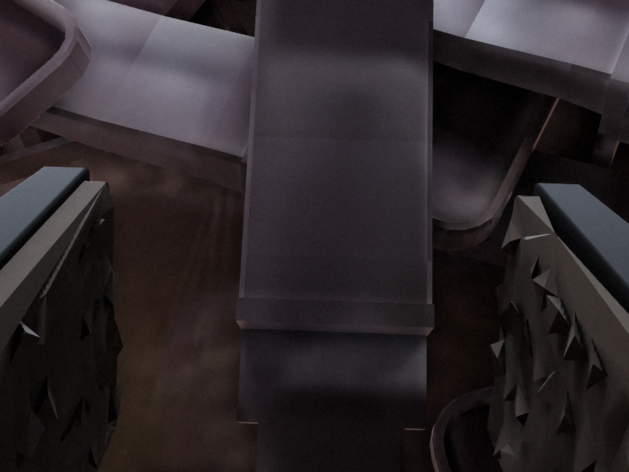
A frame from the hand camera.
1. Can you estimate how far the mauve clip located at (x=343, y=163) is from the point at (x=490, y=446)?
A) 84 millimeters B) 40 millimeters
B
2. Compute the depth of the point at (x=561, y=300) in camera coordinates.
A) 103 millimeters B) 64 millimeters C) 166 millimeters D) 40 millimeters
B
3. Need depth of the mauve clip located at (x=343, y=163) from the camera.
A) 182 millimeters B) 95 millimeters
B
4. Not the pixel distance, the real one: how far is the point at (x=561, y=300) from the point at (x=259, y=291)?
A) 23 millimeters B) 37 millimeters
B
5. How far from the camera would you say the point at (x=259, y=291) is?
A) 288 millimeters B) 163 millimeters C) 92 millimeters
C
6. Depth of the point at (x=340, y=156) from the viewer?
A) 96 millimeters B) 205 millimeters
A
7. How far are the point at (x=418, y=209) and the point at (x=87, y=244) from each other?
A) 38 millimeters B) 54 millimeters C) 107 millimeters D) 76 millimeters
A
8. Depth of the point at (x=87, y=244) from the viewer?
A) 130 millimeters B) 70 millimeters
B
